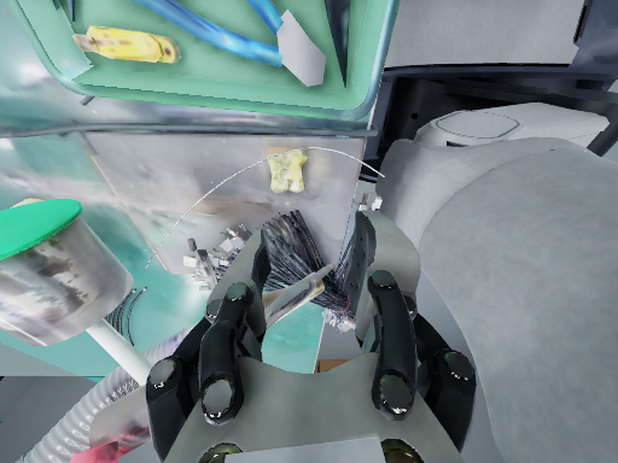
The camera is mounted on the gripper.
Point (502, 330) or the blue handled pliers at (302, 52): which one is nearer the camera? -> It looks like the blue handled pliers at (302, 52) is nearer.
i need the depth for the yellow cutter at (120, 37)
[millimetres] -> Estimated at 140 mm.
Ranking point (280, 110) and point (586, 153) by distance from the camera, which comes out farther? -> The more distant is point (586, 153).
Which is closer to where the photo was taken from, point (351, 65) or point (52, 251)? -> The nearer one is point (52, 251).
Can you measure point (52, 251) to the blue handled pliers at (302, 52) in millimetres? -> They're about 188 mm apart.
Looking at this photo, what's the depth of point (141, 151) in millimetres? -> Maybe 199 mm.
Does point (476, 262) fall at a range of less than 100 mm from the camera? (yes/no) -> No.
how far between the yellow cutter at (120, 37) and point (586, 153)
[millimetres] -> Close to 406 mm.
